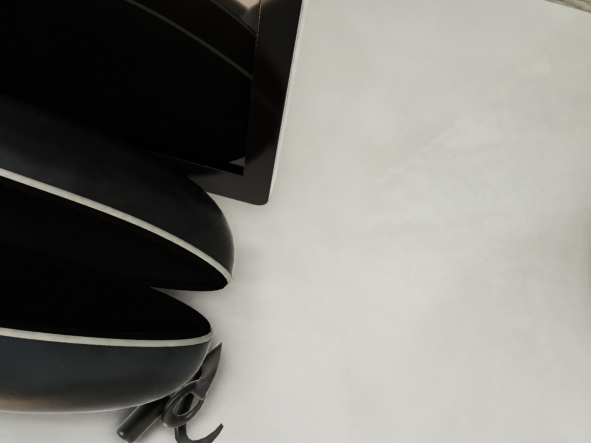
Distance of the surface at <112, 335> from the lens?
It's 0.162 m away.
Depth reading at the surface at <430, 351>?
Somewhere near 0.223 m.
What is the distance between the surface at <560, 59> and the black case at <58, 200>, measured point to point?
They're about 0.263 m apart.
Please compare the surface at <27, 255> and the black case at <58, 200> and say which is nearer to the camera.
The closer one is the black case at <58, 200>.
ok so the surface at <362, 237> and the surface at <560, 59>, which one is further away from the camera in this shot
The farther one is the surface at <560, 59>.
